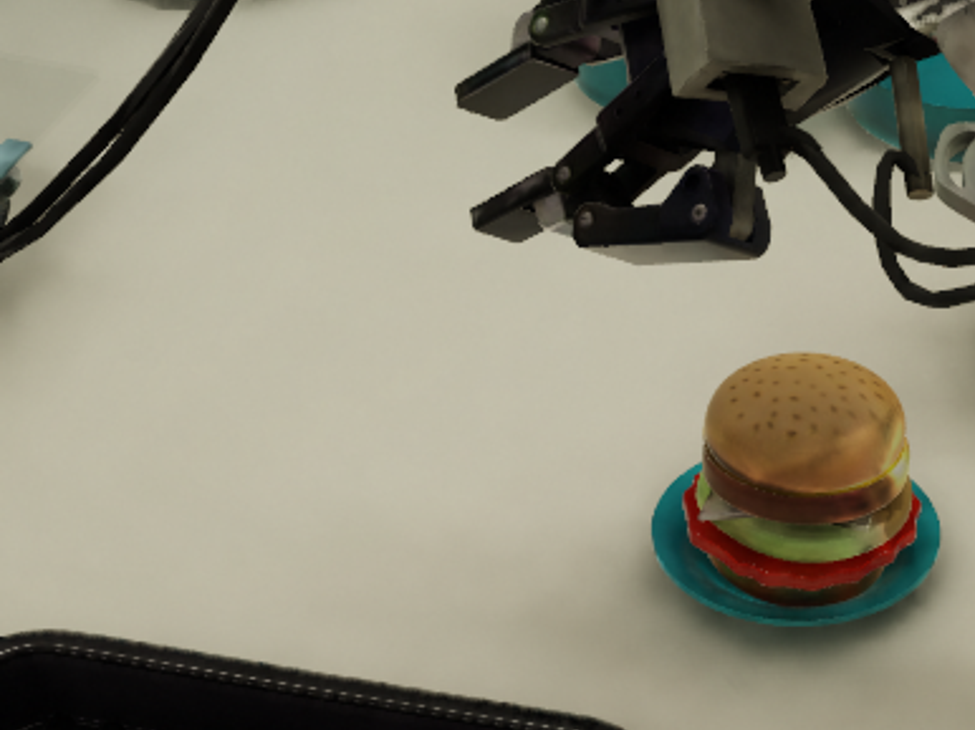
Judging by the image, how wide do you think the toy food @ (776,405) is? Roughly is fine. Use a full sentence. Width-wise, the toy food @ (776,405) comes in at 7 cm.
